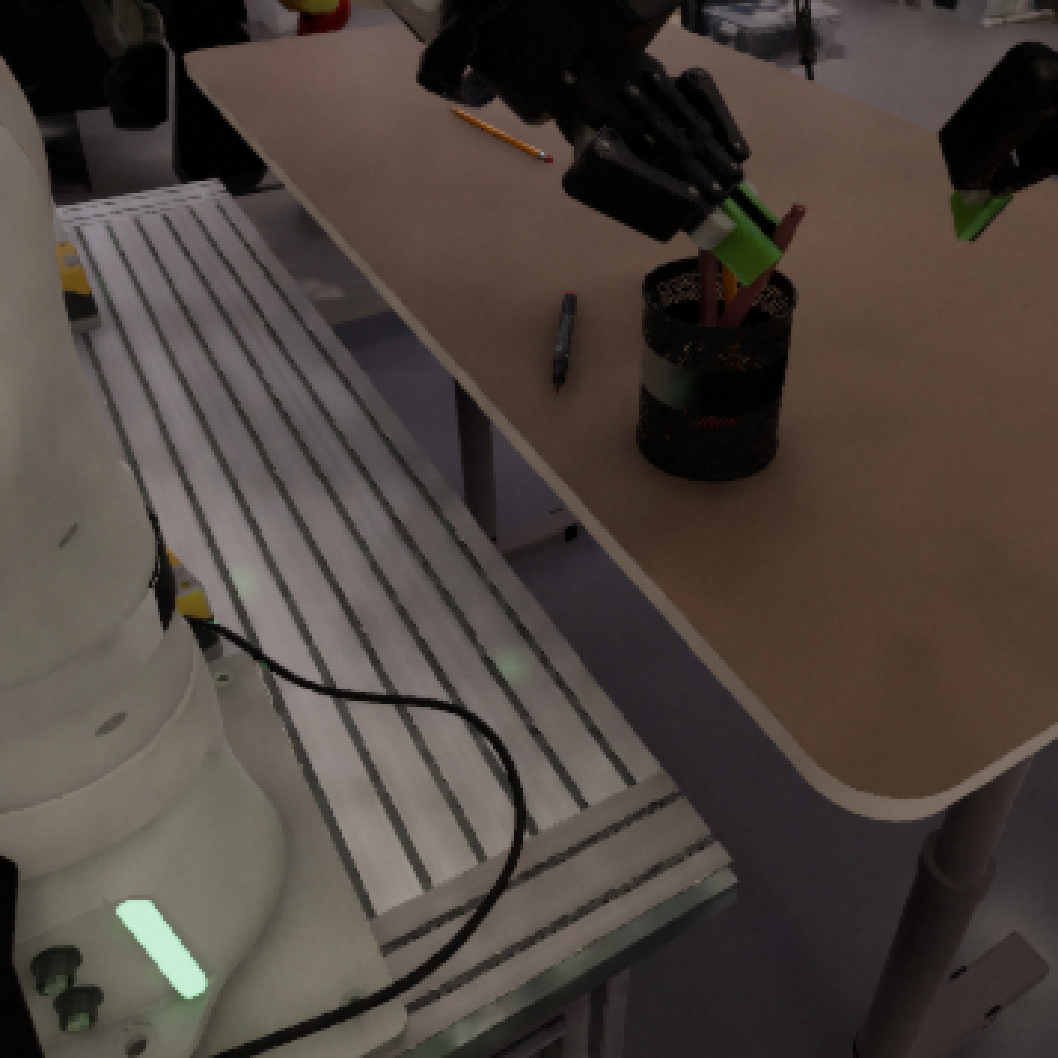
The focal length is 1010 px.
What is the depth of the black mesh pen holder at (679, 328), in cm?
54.4
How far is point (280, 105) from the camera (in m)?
1.059
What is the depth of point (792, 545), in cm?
52.0
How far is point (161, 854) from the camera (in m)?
0.398
